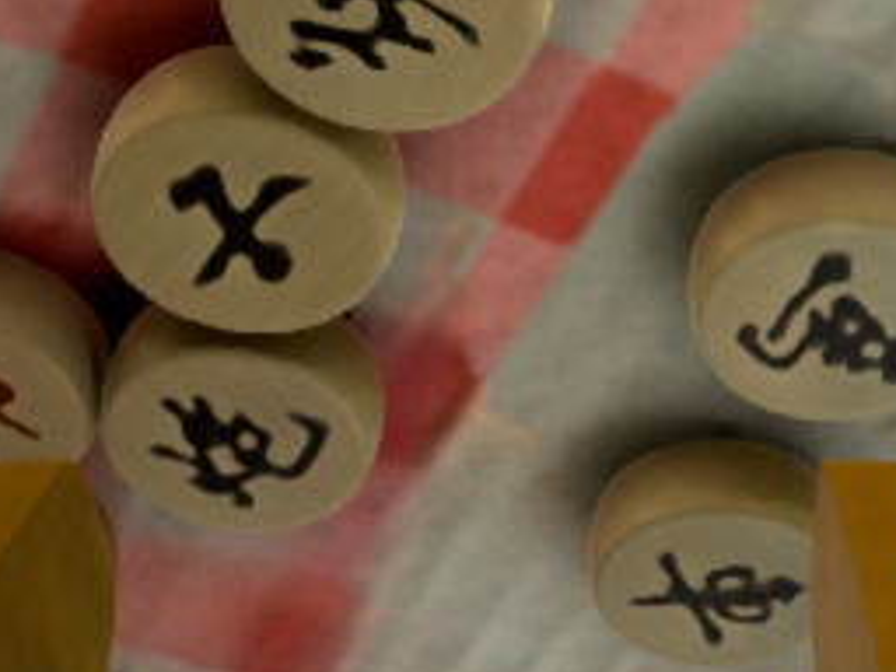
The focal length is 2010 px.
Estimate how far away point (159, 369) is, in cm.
18.3
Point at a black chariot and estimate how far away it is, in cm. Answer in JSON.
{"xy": [691, 565], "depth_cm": 20.1}
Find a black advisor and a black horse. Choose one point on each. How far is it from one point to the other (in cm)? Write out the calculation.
Black advisor: pixel (176, 180), depth ≈ 16.8 cm
Black horse: pixel (852, 334), depth ≈ 17.9 cm
Offset across the image ≈ 5.9 cm
Depth offset = 17.9 − 16.8 = 1.1 cm
Straight-line distance = √(offset across the image² + depth offset²) = √(5.9² + 1.1²) = 6.0 cm
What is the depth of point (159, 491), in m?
0.19
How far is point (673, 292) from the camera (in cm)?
19.0
